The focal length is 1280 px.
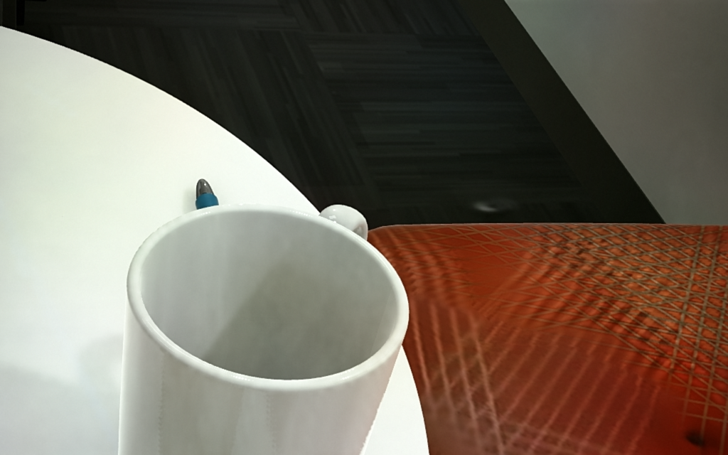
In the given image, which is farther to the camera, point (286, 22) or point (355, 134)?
point (286, 22)

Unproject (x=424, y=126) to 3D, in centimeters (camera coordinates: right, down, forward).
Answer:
(10.1, -16.8, 211.7)

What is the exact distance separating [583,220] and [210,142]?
1.387 m

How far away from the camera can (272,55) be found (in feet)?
7.182

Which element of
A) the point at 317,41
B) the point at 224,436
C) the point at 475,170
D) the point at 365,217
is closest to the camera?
the point at 224,436

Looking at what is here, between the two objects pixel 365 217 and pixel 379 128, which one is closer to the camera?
pixel 365 217

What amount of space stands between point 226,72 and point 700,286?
1.155 m

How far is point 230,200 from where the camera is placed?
2.115ft

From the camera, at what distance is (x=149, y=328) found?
0.390 meters

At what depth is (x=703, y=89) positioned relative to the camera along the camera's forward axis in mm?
1776

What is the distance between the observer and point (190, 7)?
225.8 cm

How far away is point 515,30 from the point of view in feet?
7.482

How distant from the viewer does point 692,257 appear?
1.176 metres

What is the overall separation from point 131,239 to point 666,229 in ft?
2.369

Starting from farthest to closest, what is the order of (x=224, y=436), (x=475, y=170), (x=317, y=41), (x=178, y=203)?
(x=317, y=41) > (x=475, y=170) > (x=178, y=203) > (x=224, y=436)

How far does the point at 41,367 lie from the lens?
53.3 centimetres

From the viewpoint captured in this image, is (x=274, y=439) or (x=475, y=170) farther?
(x=475, y=170)

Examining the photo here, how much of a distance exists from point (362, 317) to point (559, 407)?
1.800 ft

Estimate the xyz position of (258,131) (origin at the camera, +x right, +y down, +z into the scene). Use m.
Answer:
(-0.165, -0.150, 2.004)

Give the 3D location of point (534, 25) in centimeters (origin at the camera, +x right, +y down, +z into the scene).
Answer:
(29.6, -35.0, 222.2)

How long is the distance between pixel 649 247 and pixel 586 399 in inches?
9.56

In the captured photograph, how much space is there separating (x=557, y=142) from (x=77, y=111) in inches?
60.87

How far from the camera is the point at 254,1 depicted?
232.1 cm
